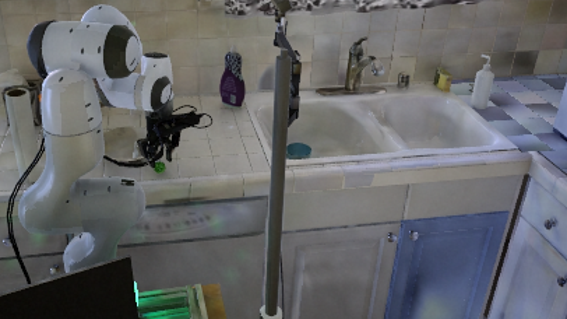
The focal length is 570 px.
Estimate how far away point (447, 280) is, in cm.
204.6
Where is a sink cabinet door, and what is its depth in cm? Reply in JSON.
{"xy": [448, 274], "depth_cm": 203.4}
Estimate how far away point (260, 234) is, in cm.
178.3
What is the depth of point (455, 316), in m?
2.145
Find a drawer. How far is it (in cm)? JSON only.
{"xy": [546, 207], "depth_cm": 179.6}
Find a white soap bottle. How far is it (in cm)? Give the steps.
Position in the image: (479, 86)
Edges: (477, 108), (489, 56)
Span in the image = √((489 − 477)² + (108 − 56)²) = 53 px
Real span ≈ 20.3 cm
Depth = focal length × real span ÷ span in the image = 570 × 20.3 ÷ 53 = 218.3 cm
